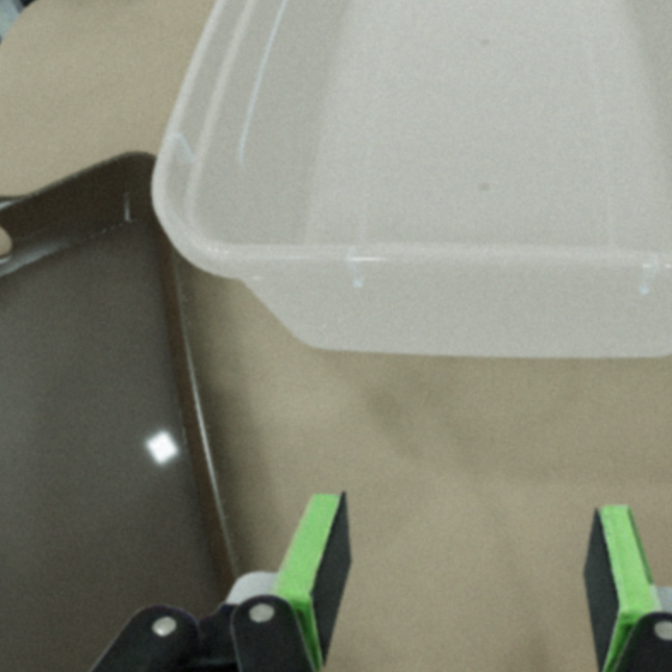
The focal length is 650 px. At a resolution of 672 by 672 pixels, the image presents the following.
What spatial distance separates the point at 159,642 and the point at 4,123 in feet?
1.358

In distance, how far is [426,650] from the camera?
0.218 metres

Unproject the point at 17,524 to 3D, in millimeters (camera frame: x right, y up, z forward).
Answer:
(-148, -81, 268)

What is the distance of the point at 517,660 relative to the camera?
21.0cm

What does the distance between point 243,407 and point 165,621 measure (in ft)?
0.544

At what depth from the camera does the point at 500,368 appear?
0.858 ft

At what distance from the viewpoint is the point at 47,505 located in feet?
0.883

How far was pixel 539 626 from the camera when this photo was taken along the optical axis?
0.214 meters

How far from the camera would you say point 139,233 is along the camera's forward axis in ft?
1.069

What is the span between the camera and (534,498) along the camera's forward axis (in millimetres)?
235

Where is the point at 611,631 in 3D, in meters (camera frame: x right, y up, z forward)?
(0.052, -0.057, 0.109)

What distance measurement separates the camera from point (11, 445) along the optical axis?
0.286 meters

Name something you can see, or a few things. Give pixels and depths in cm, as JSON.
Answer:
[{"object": "clear plastic box", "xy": [613, 48], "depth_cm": 33.4}]
